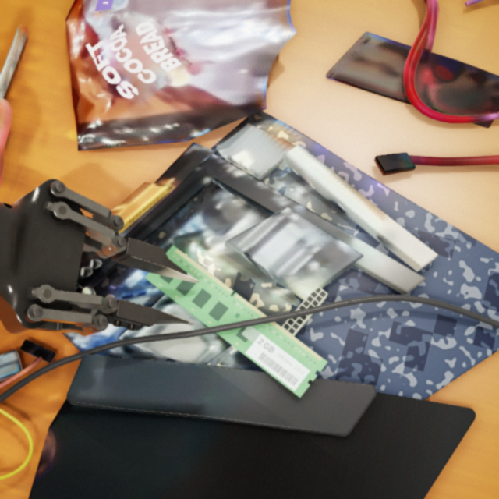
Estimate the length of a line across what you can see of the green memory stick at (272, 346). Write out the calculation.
Actual span ≈ 3.0 cm
Endpoints: (258, 365), (285, 329)
Span in pixels = √((285 − 258)² + (365 − 329)²) = 45 px
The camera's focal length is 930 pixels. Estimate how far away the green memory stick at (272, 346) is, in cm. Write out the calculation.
Depth = focal length × actual span ÷ span in pixels = 930 × 3.0 ÷ 45 = 62.0 cm
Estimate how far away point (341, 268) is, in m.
0.64
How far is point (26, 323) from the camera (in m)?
0.53
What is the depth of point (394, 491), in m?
0.60
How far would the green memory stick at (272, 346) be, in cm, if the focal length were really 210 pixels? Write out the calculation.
Depth = focal length × actual span ÷ span in pixels = 210 × 3.0 ÷ 45 = 14.0 cm
